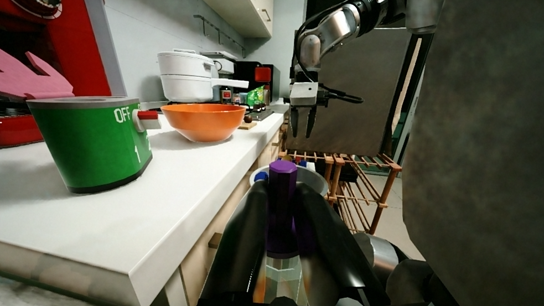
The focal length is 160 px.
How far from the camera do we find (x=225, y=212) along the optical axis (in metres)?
0.253

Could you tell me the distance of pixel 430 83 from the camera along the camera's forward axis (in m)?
0.140

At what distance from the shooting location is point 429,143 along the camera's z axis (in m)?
0.140

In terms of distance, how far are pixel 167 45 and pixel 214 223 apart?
3.066ft

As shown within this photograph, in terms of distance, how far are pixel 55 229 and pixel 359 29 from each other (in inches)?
18.03

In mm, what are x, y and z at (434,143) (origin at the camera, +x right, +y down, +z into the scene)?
(131, -7, 135)

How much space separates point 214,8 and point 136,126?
4.392ft

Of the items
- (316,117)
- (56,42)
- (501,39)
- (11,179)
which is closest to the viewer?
(501,39)

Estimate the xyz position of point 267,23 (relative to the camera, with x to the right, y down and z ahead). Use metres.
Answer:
(-0.048, -1.096, 1.404)

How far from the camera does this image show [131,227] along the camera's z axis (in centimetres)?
11.9

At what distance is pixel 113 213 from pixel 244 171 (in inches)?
6.51

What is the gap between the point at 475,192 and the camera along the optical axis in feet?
0.341

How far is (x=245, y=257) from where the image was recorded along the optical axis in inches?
1.79

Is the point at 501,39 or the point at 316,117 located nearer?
the point at 501,39

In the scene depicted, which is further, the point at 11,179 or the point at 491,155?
the point at 11,179

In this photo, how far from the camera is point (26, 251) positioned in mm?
102

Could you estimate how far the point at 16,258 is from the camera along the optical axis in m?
0.108

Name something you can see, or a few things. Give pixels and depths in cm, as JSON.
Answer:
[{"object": "orange bowl", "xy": [206, 124], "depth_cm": 27.2}, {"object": "green toy appliance", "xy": [87, 131], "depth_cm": 13.7}, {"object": "white pot", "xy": [181, 84], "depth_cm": 62.1}]
